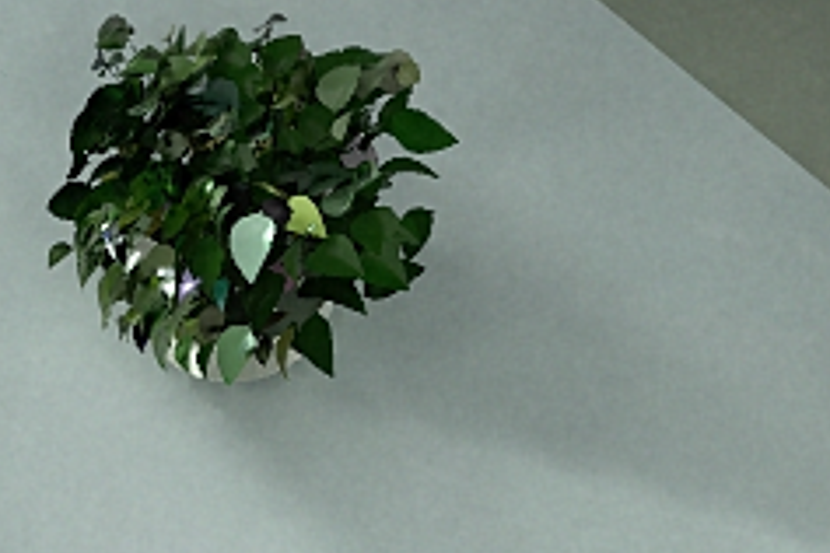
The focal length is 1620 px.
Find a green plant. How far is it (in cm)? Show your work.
Pixel: (204, 250)
Endpoints: (70, 147), (420, 250)
Size in pixels = sqrt((420 - 70)^2 + (250 - 147)^2) = 365 px
Actual size ≈ 38.3 cm
Depth = focal length * actual size / size in pixels = 1620 * 38.3 / 365 = 170.0 cm
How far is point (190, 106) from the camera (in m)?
1.730
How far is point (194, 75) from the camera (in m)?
1.682
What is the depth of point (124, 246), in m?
1.632
